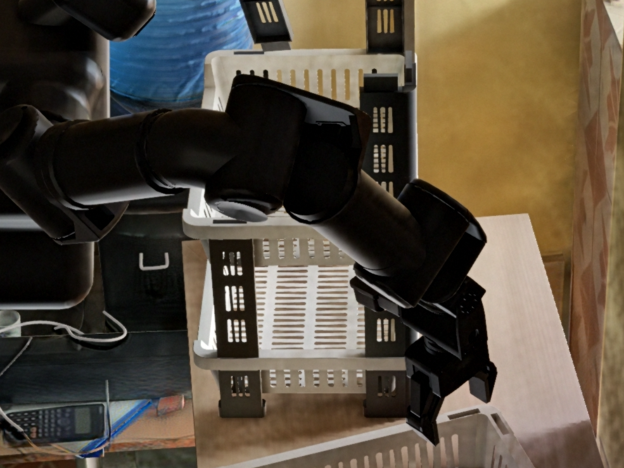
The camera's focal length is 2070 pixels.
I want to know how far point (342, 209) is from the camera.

6.5 feet.

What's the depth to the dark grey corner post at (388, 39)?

9.2 feet.

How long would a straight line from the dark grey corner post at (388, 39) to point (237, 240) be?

1.5 feet.

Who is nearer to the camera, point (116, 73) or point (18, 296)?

Point (18, 296).

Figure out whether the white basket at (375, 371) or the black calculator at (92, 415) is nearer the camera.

The white basket.

